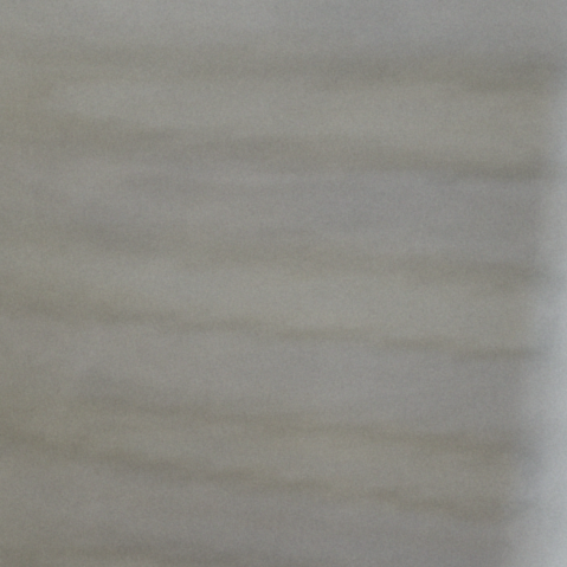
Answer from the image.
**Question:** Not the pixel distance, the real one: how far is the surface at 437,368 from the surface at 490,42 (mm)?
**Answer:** Around 28 mm, point to point.

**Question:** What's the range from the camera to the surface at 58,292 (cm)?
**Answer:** Roughly 8.7 cm.

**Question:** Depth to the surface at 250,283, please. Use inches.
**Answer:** Its depth is about 3.3 in.

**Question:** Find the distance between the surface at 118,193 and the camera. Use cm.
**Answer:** It's about 8.3 cm away.

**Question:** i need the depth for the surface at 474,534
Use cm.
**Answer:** Around 8.7 cm.

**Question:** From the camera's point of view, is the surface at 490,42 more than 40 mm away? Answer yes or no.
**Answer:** yes

